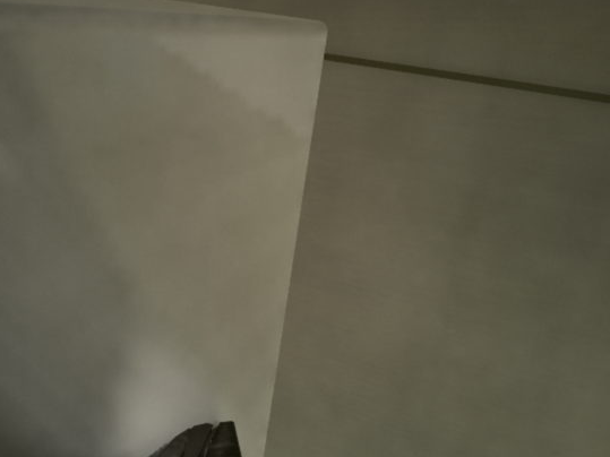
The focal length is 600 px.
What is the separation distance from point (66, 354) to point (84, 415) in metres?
0.012

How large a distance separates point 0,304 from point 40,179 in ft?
0.045

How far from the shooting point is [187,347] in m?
0.103

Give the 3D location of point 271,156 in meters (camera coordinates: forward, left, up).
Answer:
(0.115, 0.007, 0.014)

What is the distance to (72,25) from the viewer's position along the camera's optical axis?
59 millimetres

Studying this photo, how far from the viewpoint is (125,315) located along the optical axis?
83 millimetres

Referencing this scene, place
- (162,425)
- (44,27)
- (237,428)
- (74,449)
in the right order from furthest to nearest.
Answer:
(237,428)
(162,425)
(74,449)
(44,27)

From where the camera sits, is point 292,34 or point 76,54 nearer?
point 76,54

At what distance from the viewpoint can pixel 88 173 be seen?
68 millimetres

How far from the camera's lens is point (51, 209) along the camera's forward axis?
64 millimetres

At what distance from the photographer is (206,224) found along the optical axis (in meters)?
0.098

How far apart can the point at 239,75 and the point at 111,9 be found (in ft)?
0.102

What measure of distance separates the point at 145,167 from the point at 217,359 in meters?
0.051

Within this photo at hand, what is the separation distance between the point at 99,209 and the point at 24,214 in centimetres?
1.2

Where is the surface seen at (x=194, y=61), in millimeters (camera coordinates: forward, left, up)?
(82, 15, 23)

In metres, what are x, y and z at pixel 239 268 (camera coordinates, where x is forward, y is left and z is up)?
(0.115, 0.013, -0.008)

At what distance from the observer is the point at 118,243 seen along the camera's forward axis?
0.077m

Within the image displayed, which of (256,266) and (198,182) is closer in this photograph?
(198,182)

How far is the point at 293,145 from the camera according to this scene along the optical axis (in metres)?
0.124

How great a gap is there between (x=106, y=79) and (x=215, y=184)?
33mm

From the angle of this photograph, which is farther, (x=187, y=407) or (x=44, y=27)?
(x=187, y=407)

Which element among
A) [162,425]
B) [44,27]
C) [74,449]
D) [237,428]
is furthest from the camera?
[237,428]

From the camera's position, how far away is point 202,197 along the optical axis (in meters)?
0.094
